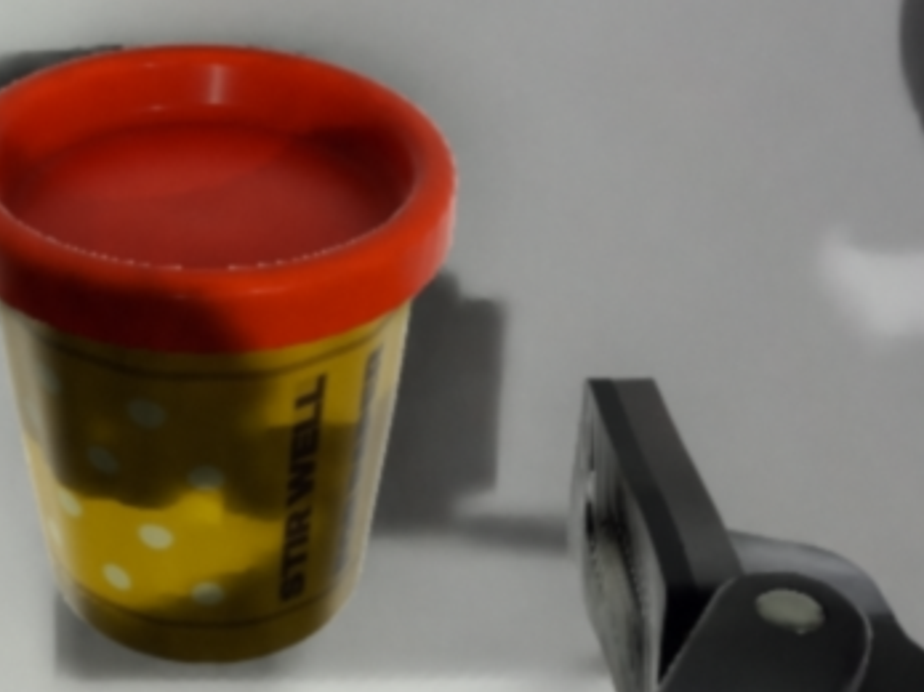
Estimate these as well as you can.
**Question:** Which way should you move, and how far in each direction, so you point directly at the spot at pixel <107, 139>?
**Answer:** 0.014 m left and 0.027 m up

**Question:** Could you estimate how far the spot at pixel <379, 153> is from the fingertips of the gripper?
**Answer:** 0.033 m

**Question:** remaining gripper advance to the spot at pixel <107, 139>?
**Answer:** 0.015 m

